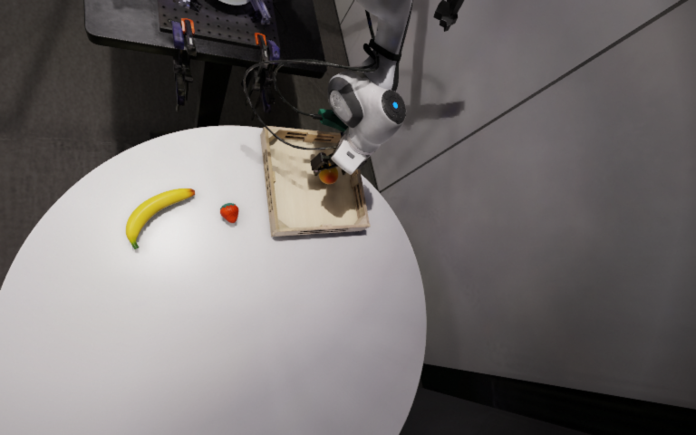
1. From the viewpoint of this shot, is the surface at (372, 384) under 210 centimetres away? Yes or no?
yes
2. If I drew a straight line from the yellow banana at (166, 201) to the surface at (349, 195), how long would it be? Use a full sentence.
The vector from the yellow banana at (166, 201) to the surface at (349, 195) has a length of 49.8 centimetres.
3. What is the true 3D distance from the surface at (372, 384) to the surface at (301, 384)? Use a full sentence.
Measured point to point, the surface at (372, 384) and the surface at (301, 384) are 20.2 centimetres apart.
